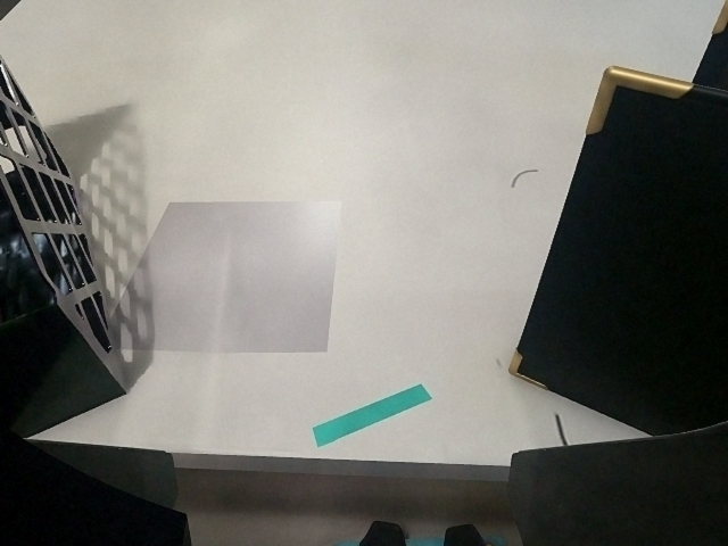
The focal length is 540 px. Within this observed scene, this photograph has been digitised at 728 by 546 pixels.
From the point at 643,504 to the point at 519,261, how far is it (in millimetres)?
354

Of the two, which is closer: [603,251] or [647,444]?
[647,444]

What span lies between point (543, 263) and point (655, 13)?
1.427 ft

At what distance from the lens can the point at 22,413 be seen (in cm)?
31.8

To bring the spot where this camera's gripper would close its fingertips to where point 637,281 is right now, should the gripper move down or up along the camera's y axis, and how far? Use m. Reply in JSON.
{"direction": "up", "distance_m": 0.039}

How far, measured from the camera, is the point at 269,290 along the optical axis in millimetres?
398

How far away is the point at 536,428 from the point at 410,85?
0.380 m

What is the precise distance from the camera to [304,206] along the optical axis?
45.4cm

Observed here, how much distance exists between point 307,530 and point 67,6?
3.050 feet

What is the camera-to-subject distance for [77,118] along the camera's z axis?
55.2 centimetres

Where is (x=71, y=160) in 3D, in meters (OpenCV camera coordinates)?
(-0.277, -0.106, 0.508)

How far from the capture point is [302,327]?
0.376m

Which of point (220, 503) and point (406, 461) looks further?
point (220, 503)

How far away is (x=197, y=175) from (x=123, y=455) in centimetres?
42.6

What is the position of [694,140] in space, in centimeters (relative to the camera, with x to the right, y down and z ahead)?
(11.3, -4.5, 18.4)

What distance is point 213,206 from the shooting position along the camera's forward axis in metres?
0.459

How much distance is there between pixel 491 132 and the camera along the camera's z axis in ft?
1.660

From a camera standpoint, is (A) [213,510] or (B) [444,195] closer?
(B) [444,195]

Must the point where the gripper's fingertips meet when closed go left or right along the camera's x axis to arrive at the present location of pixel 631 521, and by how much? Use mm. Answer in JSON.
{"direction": "right", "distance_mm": 38}

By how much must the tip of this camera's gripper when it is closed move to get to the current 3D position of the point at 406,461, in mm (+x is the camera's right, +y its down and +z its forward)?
(30, 67, 198)

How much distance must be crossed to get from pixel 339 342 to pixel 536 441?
139 mm

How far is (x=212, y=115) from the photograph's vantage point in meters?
0.545

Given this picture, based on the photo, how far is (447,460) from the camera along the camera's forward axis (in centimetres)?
31.3

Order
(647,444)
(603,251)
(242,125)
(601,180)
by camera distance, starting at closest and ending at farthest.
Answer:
(647,444), (601,180), (603,251), (242,125)

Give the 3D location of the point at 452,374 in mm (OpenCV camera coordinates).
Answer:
(57, 66, 348)

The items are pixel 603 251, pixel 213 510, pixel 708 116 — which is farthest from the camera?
pixel 213 510

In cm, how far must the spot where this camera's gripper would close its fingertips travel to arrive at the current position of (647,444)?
6.9
